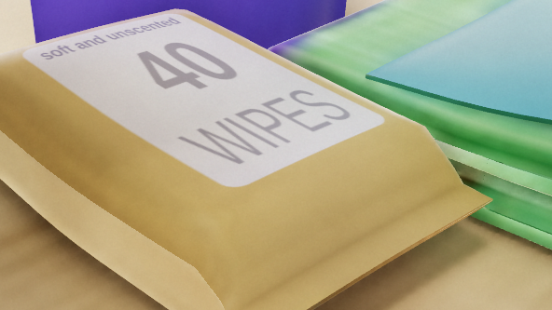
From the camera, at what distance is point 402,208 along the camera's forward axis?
0.214 m

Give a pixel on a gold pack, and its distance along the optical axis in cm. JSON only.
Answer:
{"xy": [220, 218], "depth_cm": 18.3}

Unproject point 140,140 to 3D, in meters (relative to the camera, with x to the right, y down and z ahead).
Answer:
(-0.031, -0.003, 0.207)

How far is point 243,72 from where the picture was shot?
0.241 meters

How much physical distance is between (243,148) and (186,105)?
0.077ft

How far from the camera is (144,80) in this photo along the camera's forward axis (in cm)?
23.1

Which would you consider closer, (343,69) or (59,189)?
(59,189)

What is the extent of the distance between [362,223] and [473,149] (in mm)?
48

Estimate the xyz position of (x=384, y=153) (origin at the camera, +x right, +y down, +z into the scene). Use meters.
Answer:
(0.026, 0.000, 0.214)

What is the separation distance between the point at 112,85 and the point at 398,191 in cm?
7.6

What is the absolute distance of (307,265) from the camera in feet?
0.633

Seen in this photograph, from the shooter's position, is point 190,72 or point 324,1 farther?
point 324,1

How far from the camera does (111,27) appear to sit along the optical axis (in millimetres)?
257

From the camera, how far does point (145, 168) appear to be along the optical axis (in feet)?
0.649

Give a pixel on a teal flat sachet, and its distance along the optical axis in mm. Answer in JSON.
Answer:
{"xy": [538, 39], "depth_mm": 277}

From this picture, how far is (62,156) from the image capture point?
20.7 cm

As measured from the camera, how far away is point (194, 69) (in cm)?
23.9

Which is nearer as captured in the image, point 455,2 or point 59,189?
point 59,189

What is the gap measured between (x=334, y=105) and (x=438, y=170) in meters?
0.031
